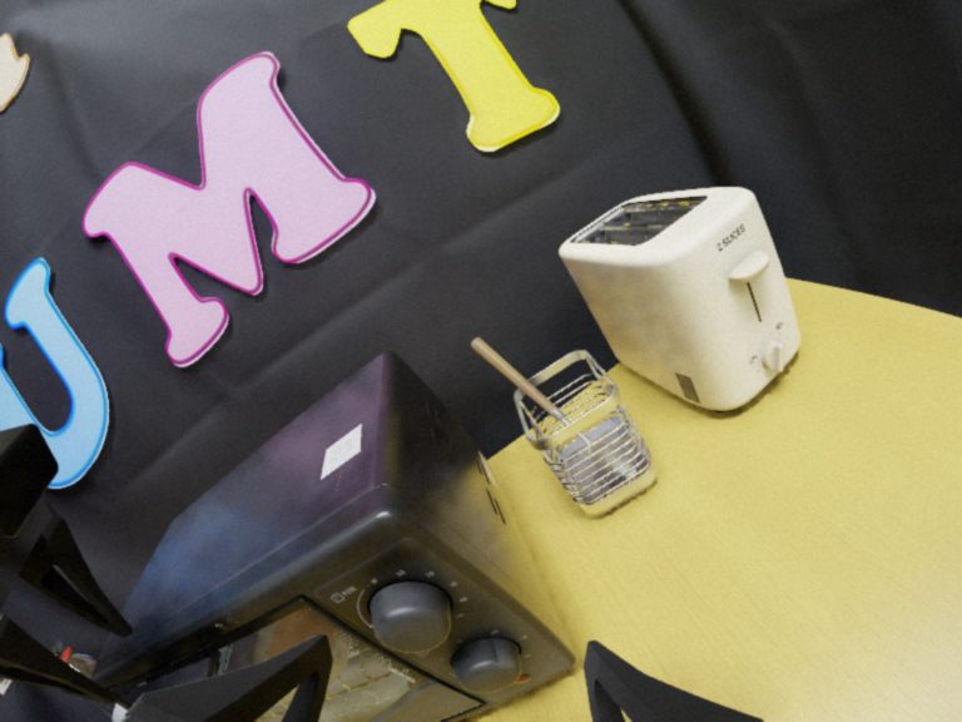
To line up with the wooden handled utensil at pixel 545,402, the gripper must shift right.
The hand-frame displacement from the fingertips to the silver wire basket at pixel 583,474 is 10.4 centimetres to the right, 2.5 centimetres down and 26.0 centimetres forward.
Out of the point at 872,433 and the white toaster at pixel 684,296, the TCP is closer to the white toaster at pixel 684,296.
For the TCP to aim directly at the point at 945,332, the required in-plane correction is 40.5 centimetres to the right and 11.8 centimetres up.
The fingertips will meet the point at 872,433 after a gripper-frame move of 29.4 centimetres to the right, 4.1 centimetres up and 9.7 centimetres forward.
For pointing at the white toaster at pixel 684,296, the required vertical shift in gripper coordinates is up.
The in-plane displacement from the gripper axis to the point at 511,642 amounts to 2.5 centimetres to the right and 5.3 centimetres down.
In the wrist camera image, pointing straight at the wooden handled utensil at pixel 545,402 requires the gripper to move up.
